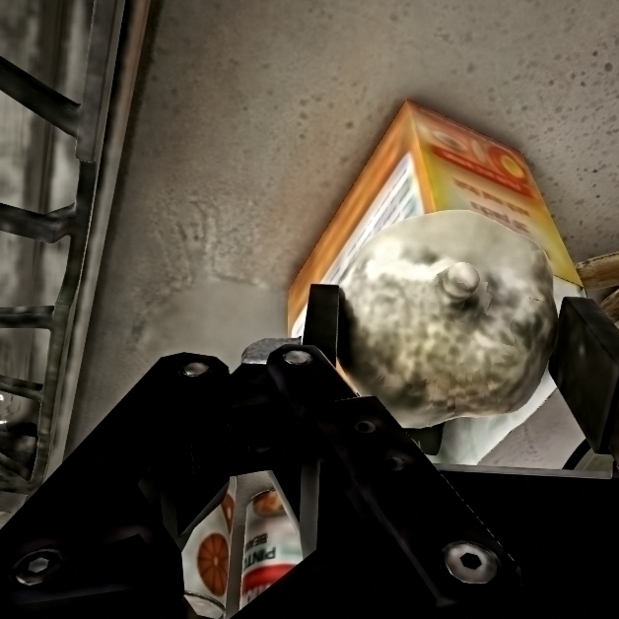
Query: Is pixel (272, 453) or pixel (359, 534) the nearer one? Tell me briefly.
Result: Pixel (359, 534).
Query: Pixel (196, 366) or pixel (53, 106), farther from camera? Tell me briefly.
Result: Pixel (53, 106), I'd say.
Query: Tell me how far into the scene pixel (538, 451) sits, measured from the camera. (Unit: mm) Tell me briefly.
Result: Approximately 529 mm.
